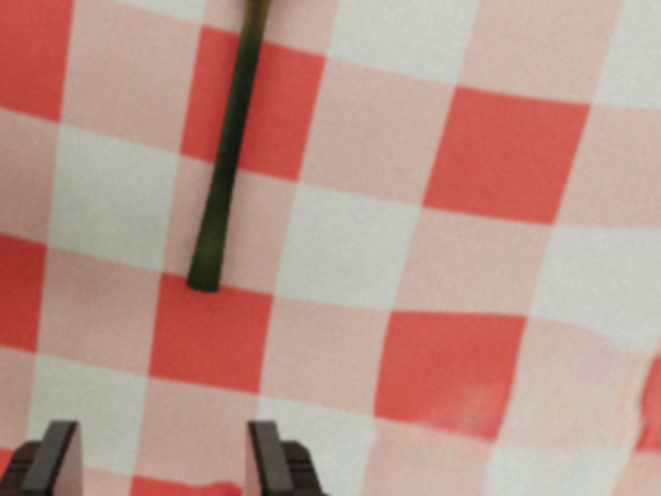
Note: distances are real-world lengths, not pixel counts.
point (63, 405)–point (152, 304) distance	0.048 m
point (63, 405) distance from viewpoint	0.276 m
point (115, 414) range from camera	0.279 m
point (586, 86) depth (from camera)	0.277 m
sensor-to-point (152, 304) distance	0.273 m
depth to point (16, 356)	0.271 m
